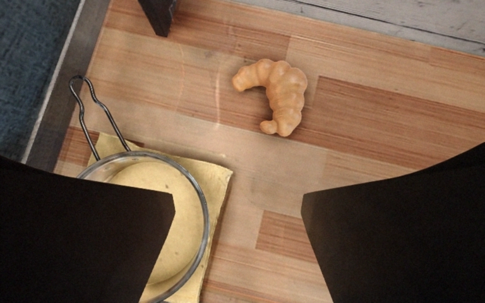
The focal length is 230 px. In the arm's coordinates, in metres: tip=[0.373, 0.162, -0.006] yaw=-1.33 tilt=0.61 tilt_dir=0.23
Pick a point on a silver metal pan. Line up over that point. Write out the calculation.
Silver metal pan: pixel (118, 162)
Going straight down, the gripper lands at: (239, 191)
Offset right in the image ≈ -0.084 m
Offset up in the image ≈ 0.022 m
Image right, in the arm's axes = (cos(yaw), sin(yaw)) = (cos(-1.33), sin(-1.33)) = (0.238, -0.971)
Image up, in the arm's axes = (-sin(yaw), cos(yaw)) = (0.971, 0.238)
Move = offset right × image right + offset up × image up = -0.084 × (0.238, -0.971) + 0.022 × (0.971, 0.238) = (0.001, 0.087) m
New position = tip + move = (0.373, 0.162) + (0.001, 0.087) = (0.374, 0.249) m
Length of the move = √(0.001² + 0.087²) = 0.087 m
Already lined up (within 0.02 m)? 0.087 ≥ 0.02, so no
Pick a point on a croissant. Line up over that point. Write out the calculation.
Croissant: pixel (281, 91)
Going straight down, the gripper lands at: (239, 191)
Offset right in the image ≈ 0.031 m
Offset up in the image ≈ 0.074 m
Image right, in the arm's axes = (cos(yaw), sin(yaw)) = (cos(-1.33), sin(-1.33)) = (0.238, -0.971)
Image up, in the arm's axes = (-sin(yaw), cos(yaw)) = (0.971, 0.238)
Move = offset right × image right + offset up × image up = 0.031 × (0.238, -0.971) + 0.074 × (0.971, 0.238) = (0.079, -0.012) m
New position = tip + move = (0.373, 0.162) + (0.079, -0.012) = (0.452, 0.150) m
Length of the move = √(0.079² + (-0.012)²) = 0.080 m
Already lined up (within 0.02 m)? 0.080 ≥ 0.02, so no
